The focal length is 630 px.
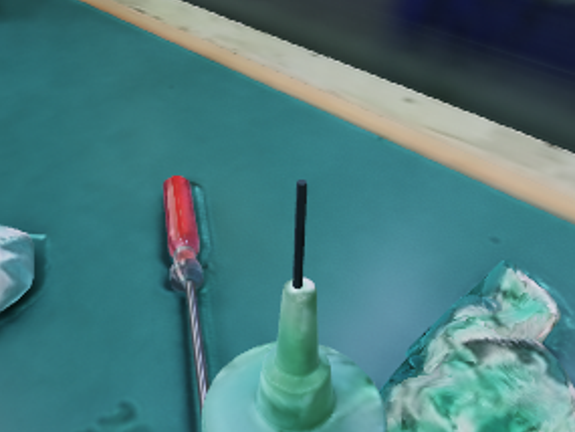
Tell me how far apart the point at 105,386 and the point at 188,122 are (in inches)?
6.00

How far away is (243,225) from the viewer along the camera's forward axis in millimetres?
239

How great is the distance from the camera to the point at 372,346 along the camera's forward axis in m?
0.193

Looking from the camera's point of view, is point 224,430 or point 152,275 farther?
point 152,275

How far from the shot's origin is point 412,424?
16.4cm

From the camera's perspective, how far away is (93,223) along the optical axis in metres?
0.239

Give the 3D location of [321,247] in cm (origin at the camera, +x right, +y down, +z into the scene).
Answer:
(1.2, 1.1, 22.9)

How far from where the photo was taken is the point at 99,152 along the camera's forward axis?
0.913 ft

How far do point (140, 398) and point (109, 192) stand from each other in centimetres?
10.2

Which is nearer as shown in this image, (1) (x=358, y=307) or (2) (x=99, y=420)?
(2) (x=99, y=420)

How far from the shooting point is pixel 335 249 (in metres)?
0.229

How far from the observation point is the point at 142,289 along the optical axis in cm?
21.1

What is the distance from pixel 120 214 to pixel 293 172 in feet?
0.241

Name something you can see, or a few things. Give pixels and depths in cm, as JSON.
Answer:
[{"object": "red handled screwdriver", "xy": [188, 247], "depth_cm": 21.4}]

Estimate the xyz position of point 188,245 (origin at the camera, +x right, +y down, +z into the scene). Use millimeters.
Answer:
(-33, 10, 214)

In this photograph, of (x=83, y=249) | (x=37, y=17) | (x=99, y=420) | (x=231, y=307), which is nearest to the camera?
(x=99, y=420)

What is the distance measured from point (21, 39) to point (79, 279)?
228 millimetres

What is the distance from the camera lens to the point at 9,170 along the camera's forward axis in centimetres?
26.6
